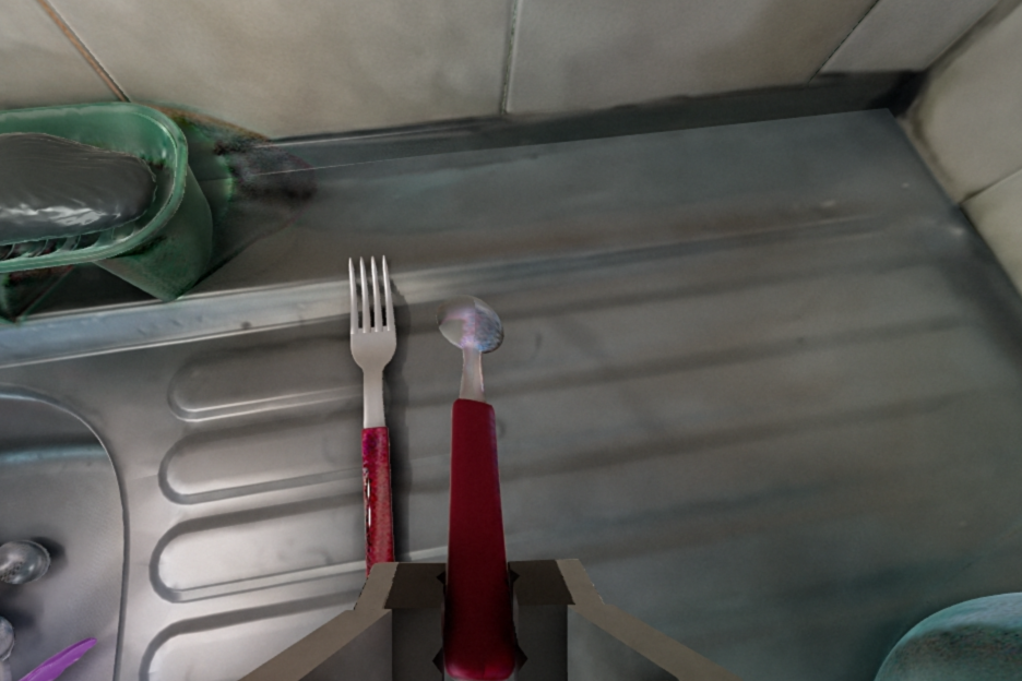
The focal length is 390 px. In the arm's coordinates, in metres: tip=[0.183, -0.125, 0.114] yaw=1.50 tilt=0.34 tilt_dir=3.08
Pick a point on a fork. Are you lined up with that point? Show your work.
Fork: at (367, 354)
Where the gripper would land: (471, 534)
Gap right in the picture ≈ -0.056 m
Gap up in the picture ≈ 0.091 m
Picture right, in the arm's axes = (cos(yaw), sin(yaw)) = (cos(1.50), sin(1.50)) = (0.071, 0.997)
Picture up, in the arm's axes = (-sin(yaw), cos(yaw)) = (-0.997, 0.071)
Move = gap right × picture right + gap up × picture up = -0.056 × (0.071, 0.997) + 0.091 × (-0.997, 0.071) = (-0.095, -0.049) m
New position = tip + move = (0.183, -0.125) + (-0.095, -0.049) = (0.088, -0.174) m
Distance to move = √((-0.095)² + (-0.049)²) = 0.107 m
Lined up (within 0.02 m)? 0.107 ≥ 0.02, so no
